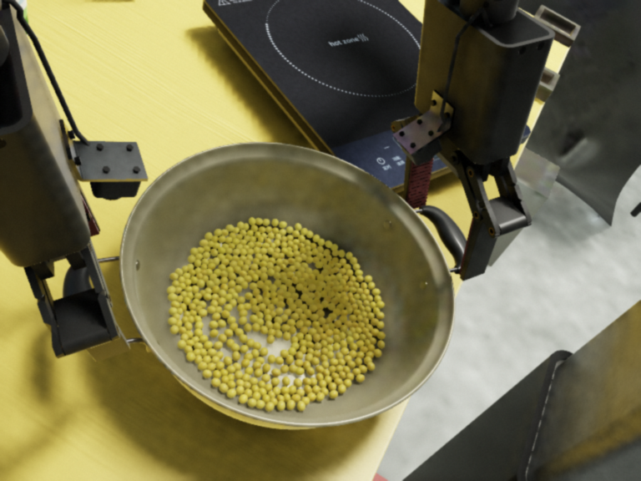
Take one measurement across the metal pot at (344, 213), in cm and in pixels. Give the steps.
True size ~ 26.7 cm
Opposite edges: (132, 209), (438, 365)
Size in pixels = sqrt((438 - 132)**2 + (365 - 209)**2) = 343 px
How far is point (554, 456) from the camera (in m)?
0.47
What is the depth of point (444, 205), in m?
0.71
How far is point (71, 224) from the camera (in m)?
0.30
